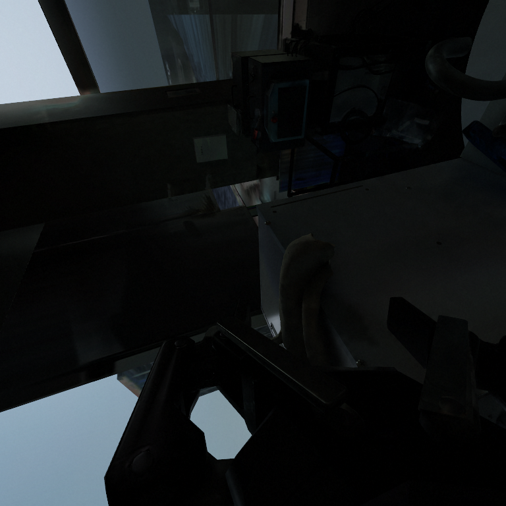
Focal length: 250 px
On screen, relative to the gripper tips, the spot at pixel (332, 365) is lower.
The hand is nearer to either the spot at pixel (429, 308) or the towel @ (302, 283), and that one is the towel @ (302, 283).
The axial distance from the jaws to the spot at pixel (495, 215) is 18 cm.
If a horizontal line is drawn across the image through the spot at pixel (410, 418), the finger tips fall above it.
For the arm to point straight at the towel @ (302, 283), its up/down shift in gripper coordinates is 2 cm down.
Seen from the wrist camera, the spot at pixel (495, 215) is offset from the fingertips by 26 cm right.
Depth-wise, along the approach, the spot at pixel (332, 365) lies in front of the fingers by 5 cm.
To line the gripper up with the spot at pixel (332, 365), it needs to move 3 cm right.
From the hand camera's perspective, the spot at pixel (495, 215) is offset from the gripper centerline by 3 cm up.
